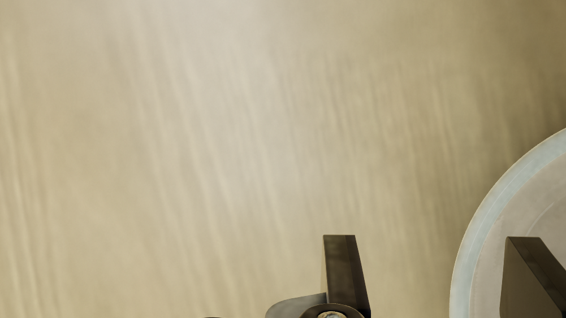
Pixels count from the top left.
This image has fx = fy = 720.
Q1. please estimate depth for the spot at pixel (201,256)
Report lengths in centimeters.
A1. around 30.1 cm

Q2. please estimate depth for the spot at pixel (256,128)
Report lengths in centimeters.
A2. around 29.1 cm

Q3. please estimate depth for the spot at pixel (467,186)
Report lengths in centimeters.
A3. around 28.2 cm

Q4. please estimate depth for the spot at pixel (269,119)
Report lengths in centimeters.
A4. around 29.0 cm

